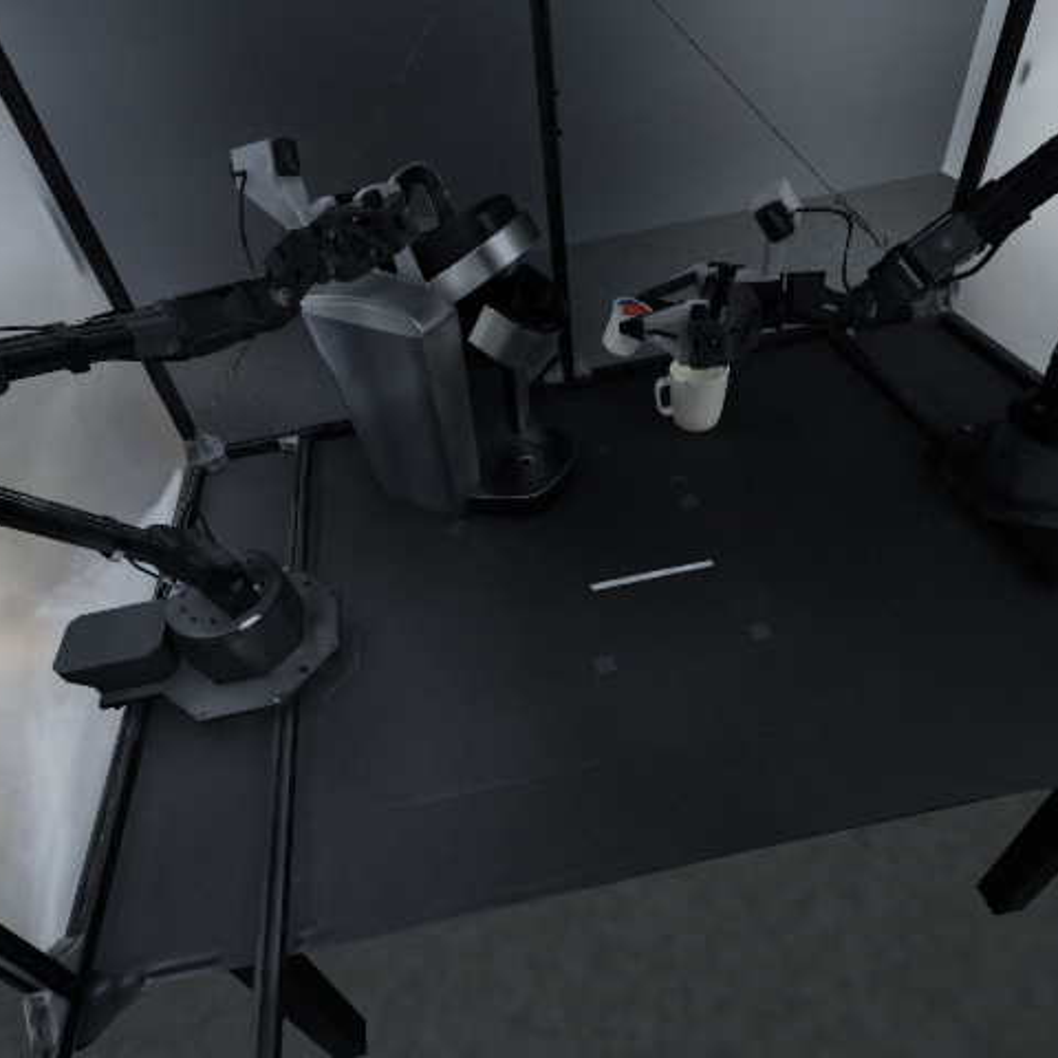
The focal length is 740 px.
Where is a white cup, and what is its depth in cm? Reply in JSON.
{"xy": [688, 397], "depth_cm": 100.6}
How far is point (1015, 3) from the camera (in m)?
0.91
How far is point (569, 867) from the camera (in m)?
0.64
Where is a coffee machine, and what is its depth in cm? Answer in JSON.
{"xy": [406, 378], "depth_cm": 83.5}
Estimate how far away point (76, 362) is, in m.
0.56
